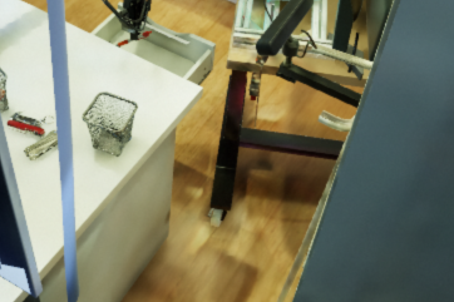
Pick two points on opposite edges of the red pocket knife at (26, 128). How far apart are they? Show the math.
Real size ≈ 9.3 cm
Edges: (7, 122), (44, 134)
Size in pixels = √((44 - 7)² + (134 - 122)²) = 39 px
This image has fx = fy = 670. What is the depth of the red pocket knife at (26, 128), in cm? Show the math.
Distance from the camera = focal length × real size / size in pixels = 670 × 9.3 / 39 = 159.8 cm
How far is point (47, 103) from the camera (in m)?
1.61
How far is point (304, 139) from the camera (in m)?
2.38
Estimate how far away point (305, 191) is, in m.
2.41
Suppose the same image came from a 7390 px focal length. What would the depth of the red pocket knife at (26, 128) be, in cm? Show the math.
Distance from the camera = focal length × real size / size in pixels = 7390 × 9.3 / 39 = 1762.2 cm
